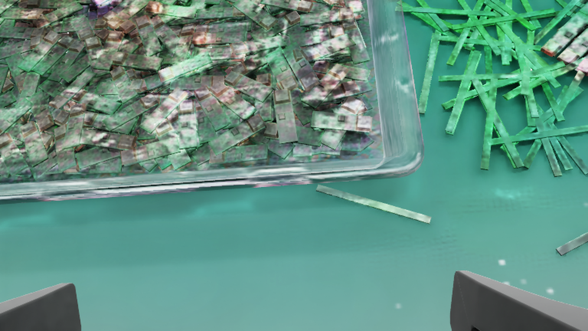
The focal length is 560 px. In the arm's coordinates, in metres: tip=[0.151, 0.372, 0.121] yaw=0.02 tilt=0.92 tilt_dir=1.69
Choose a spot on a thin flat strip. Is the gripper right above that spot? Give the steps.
Thin flat strip: at (581, 240)
Going straight down, the gripper lands: below the image
Offset right in the image ≈ 0.128 m
Offset up in the image ≈ 0.071 m
Image right, in the arm's axes = (cos(yaw), sin(yaw)) = (cos(0.02), sin(0.02)) = (1.000, 0.020)
Image up, in the arm's axes = (-sin(yaw), cos(yaw)) = (-0.020, 1.000)
Move = offset right × image right + offset up × image up = 0.128 × (1.000, 0.020) + 0.071 × (-0.020, 1.000) = (0.127, 0.074) m
New position = tip + move = (0.151, 0.372) + (0.127, 0.074) = (0.278, 0.446) m
Distance to move = √(0.127² + 0.074²) = 0.147 m
Lined up (within 0.02 m)? 0.147 ≥ 0.02, so no
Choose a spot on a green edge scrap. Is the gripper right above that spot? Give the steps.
Green edge scrap: at (421, 218)
Going straight down, the gripper lands: below the image
Offset right in the image ≈ 0.055 m
Offset up in the image ≈ 0.087 m
Image right, in the arm's axes = (cos(yaw), sin(yaw)) = (cos(0.02), sin(0.02)) = (1.000, 0.020)
Image up, in the arm's axes = (-sin(yaw), cos(yaw)) = (-0.020, 1.000)
Move = offset right × image right + offset up × image up = 0.055 × (1.000, 0.020) + 0.087 × (-0.020, 1.000) = (0.053, 0.088) m
New position = tip + move = (0.151, 0.372) + (0.053, 0.088) = (0.204, 0.460) m
Distance to move = √(0.053² + 0.088²) = 0.103 m
Lined up (within 0.02 m)? 0.103 ≥ 0.02, so no
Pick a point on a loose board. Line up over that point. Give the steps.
Loose board: at (30, 11)
Going straight down, the gripper lands: below the image
Offset right in the image ≈ -0.189 m
Offset up in the image ≈ 0.249 m
Image right, in the arm's axes = (cos(yaw), sin(yaw)) = (cos(0.02), sin(0.02)) = (1.000, 0.020)
Image up, in the arm's axes = (-sin(yaw), cos(yaw)) = (-0.020, 1.000)
Move = offset right × image right + offset up × image up = -0.189 × (1.000, 0.020) + 0.249 × (-0.020, 1.000) = (-0.194, 0.245) m
New position = tip + move = (0.151, 0.372) + (-0.194, 0.245) = (-0.043, 0.617) m
Distance to move = √((-0.194)² + 0.245²) = 0.313 m
Already lined up (within 0.02 m)? 0.313 ≥ 0.02, so no
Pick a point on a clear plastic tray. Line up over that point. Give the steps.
Clear plastic tray: at (396, 60)
Going straight down, the gripper lands: below the image
Offset right in the image ≈ 0.050 m
Offset up in the image ≈ 0.170 m
Image right, in the arm's axes = (cos(yaw), sin(yaw)) = (cos(0.02), sin(0.02)) = (1.000, 0.020)
Image up, in the arm's axes = (-sin(yaw), cos(yaw)) = (-0.020, 1.000)
Move = offset right × image right + offset up × image up = 0.050 × (1.000, 0.020) + 0.170 × (-0.020, 1.000) = (0.047, 0.171) m
New position = tip + move = (0.151, 0.372) + (0.047, 0.171) = (0.198, 0.543) m
Distance to move = √(0.047² + 0.171²) = 0.177 m
Already lined up (within 0.02 m)? 0.177 ≥ 0.02, so no
